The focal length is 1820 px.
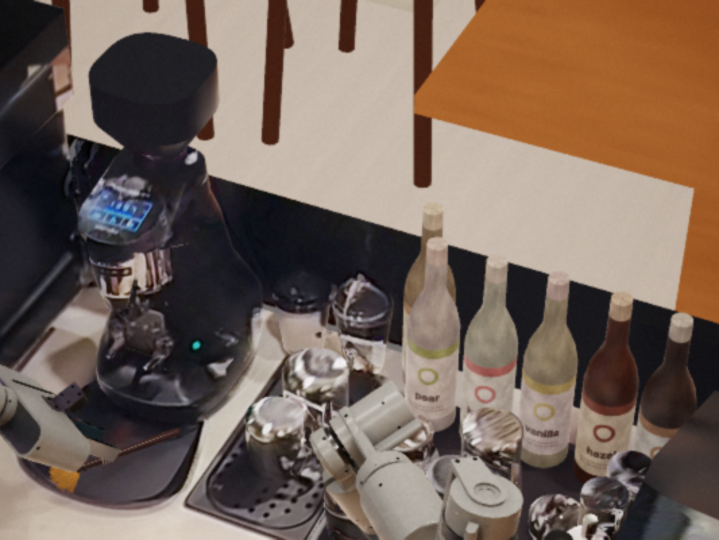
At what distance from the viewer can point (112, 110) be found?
2153mm

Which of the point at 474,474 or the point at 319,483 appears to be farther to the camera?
the point at 319,483

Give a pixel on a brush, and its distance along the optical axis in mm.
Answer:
(162,436), 2386 mm

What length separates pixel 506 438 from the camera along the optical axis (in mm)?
2259

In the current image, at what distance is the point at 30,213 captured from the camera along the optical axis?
239.0cm

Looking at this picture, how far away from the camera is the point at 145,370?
2.386 m

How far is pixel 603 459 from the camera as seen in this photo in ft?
7.528

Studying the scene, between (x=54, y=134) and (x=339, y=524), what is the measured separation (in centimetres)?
63.8

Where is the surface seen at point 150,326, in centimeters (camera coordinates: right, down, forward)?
(-27.0, 7.2, 235.1)

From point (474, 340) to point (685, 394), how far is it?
27.2cm

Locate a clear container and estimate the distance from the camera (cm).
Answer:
(364, 307), 242.2 cm

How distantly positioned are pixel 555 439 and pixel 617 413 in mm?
115

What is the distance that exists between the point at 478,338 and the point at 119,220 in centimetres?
46.7

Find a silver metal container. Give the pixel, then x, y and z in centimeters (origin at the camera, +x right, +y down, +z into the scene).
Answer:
(281, 434), at (-9.9, 20.6, 229.1)

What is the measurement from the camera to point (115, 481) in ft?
7.690

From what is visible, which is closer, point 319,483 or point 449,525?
point 449,525

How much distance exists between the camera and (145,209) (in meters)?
2.219

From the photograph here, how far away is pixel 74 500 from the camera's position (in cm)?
232.2

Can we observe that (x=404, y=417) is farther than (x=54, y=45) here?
No

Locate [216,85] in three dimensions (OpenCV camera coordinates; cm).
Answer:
(-17.3, -22.3, 219.9)

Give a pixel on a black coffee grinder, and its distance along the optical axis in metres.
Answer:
(136, 213), 2.217 metres
